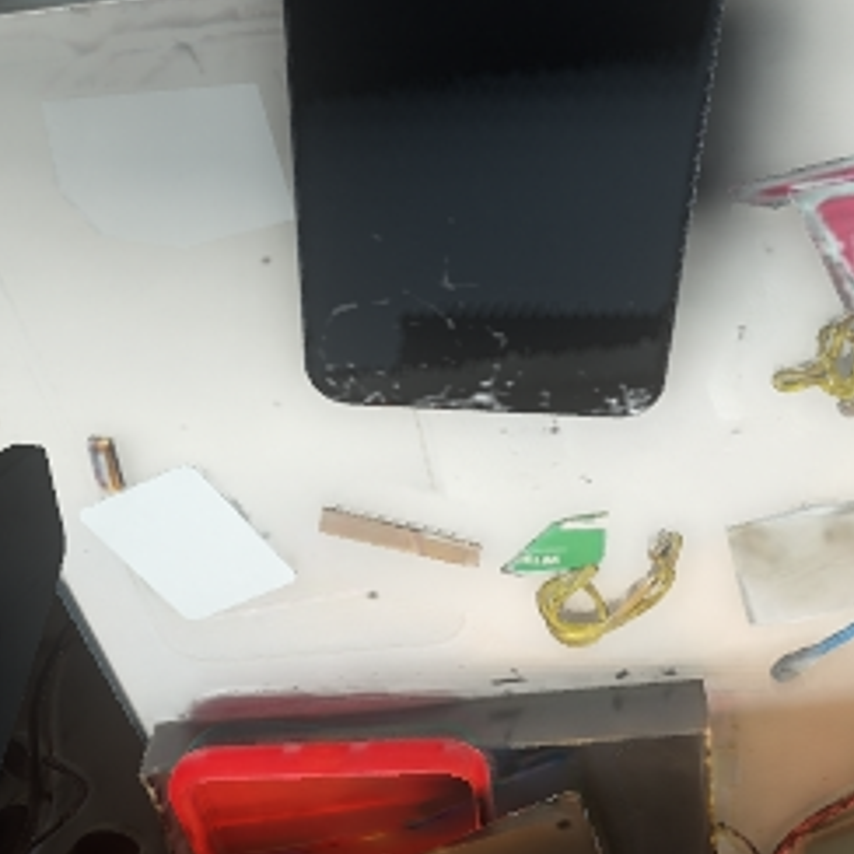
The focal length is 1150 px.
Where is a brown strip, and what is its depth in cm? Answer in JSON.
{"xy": [460, 547], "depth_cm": 27.7}
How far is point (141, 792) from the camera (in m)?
0.868
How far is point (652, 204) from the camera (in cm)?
21.8
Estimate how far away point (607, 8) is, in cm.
19.7
